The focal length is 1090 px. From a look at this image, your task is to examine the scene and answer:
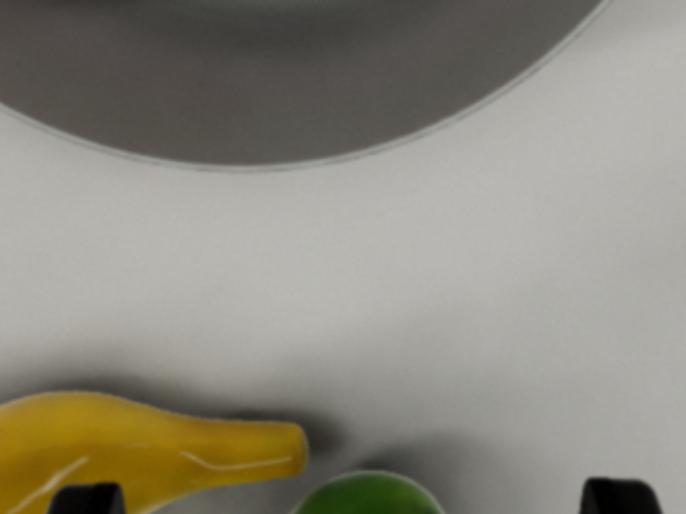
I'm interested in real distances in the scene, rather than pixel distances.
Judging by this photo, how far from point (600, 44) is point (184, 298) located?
0.284 ft

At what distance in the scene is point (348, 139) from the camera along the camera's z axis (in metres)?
0.143

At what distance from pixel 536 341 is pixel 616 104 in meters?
0.046

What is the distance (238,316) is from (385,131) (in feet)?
0.238

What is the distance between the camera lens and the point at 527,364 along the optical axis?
0.667ft

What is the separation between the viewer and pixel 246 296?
202mm

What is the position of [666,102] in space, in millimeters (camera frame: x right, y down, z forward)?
(53, -26, 181)

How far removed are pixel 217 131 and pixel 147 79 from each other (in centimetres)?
1.7

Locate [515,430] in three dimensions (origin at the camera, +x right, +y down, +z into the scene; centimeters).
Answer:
(3.3, 3.3, 21.0)

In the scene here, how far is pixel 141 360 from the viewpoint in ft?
0.688

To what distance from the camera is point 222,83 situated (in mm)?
161

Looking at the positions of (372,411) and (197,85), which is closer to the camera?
(197,85)

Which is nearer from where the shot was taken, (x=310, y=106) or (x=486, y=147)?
(x=310, y=106)

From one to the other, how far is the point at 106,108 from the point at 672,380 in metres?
0.116

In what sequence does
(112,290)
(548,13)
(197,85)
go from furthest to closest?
(112,290)
(197,85)
(548,13)

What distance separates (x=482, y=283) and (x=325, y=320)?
30 mm

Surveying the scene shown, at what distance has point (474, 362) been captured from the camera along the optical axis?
8.03 inches

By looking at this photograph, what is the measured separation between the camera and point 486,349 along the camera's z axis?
20.3 centimetres

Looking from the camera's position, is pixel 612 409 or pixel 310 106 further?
pixel 612 409

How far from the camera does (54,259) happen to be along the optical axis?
0.202 metres

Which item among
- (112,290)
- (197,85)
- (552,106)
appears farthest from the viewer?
(112,290)

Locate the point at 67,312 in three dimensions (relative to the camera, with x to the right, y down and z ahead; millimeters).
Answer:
(-52, 11, 207)

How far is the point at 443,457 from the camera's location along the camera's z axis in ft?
0.701
